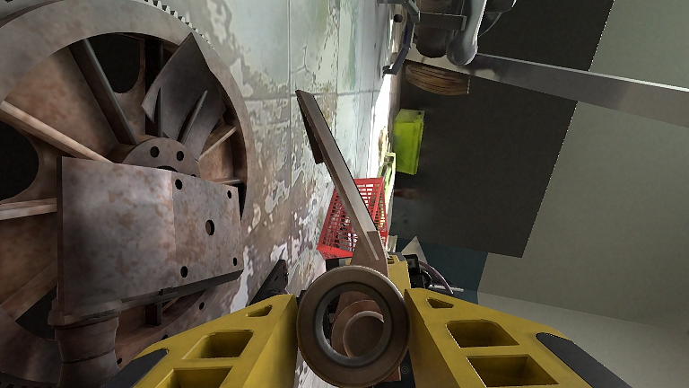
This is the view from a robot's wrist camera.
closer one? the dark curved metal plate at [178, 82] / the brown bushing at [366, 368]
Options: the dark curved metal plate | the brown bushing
the brown bushing

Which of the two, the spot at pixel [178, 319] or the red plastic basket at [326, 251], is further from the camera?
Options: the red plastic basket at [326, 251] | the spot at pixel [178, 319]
the red plastic basket at [326, 251]

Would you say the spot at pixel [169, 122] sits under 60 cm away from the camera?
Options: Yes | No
Yes

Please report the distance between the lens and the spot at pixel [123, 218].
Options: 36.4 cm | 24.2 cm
24.2 cm

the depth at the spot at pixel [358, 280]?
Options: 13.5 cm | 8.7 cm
8.7 cm

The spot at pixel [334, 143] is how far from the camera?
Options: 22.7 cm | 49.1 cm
22.7 cm

